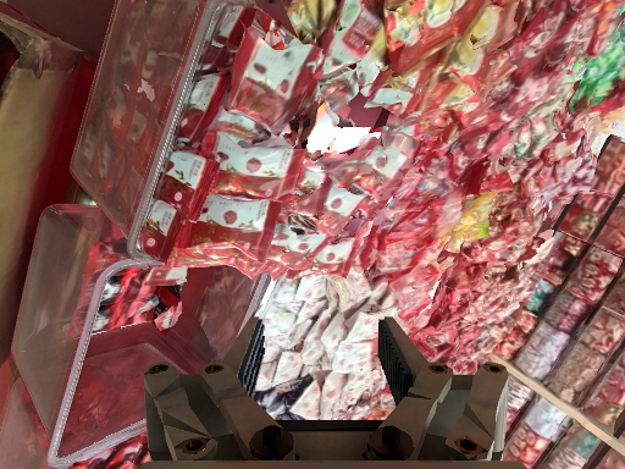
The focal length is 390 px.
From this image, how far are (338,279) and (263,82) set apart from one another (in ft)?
0.924

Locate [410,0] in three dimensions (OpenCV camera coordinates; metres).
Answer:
(0.079, -0.189, 0.313)

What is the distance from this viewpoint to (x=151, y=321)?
507 mm

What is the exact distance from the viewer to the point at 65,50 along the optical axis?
0.356 m

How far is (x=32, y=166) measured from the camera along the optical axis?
40.8 cm

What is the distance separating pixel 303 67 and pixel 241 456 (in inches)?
9.64

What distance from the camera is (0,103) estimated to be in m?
0.297

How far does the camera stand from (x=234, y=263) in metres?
0.322

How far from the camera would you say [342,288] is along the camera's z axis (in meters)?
0.482

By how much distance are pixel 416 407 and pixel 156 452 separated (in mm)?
87

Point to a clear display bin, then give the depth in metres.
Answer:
(153, 64), 0.270 metres

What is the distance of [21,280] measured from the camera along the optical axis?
0.482 meters

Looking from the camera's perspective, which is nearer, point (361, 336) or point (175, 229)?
point (175, 229)

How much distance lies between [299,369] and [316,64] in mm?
406

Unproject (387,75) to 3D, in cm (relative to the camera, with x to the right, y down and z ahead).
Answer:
(6.5, -13.8, 33.5)

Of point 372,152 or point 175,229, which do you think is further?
point 372,152

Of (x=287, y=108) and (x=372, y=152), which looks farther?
(x=372, y=152)

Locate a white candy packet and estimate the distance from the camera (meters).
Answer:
(328, 343), 0.503 meters

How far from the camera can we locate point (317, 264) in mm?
374
